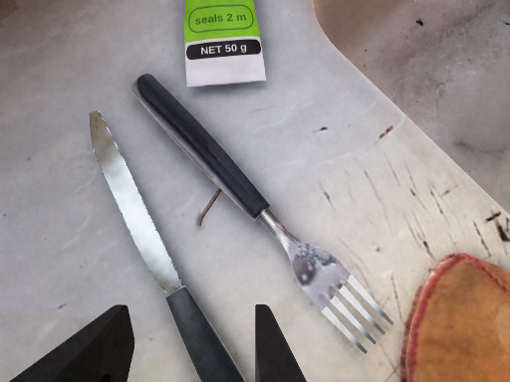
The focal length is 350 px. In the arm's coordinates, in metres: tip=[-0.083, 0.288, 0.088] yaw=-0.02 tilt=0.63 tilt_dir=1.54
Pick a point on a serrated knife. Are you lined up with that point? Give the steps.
Serrated knife: at (208, 369)
Going straight down, the gripper lands at: (218, 292)
Offset right in the image ~ -0.002 m
Offset up in the image ~ -0.029 m
Image right, in the arm's axes = (cos(yaw), sin(yaw)) = (cos(-0.02), sin(-0.02)) = (1.000, -0.020)
Image up, in the arm's axes = (-sin(yaw), cos(yaw)) = (0.020, 1.000)
Move = offset right * image right + offset up * image up = -0.002 * (1.000, -0.020) + (-0.029) * (0.020, 1.000) = (-0.003, -0.029) m
Goal = tip + move = (-0.083, 0.288) + (-0.003, -0.029) = (-0.086, 0.259) m
Length of the move = sqrt((-0.003)**2 + (-0.029)**2) = 0.029 m
Lined up (within 0.02 m)? 0.029 >= 0.02, so no
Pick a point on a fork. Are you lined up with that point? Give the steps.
Fork: at (327, 276)
Going straight down, the gripper lands at: (218, 292)
Offset right in the image ~ 0.048 m
Offset up in the image ~ 0.007 m
Image right, in the arm's axes = (cos(yaw), sin(yaw)) = (cos(-0.02), sin(-0.02)) = (1.000, -0.020)
Image up, in the arm's axes = (-sin(yaw), cos(yaw)) = (0.020, 1.000)
Move = offset right * image right + offset up * image up = 0.048 * (1.000, -0.020) + 0.007 * (0.020, 1.000) = (0.048, 0.006) m
Goal = tip + move = (-0.083, 0.288) + (0.048, 0.006) = (-0.035, 0.294) m
Length of the move = sqrt(0.048**2 + 0.006**2) = 0.048 m
Lined up (within 0.02 m)? 0.048 >= 0.02, so no
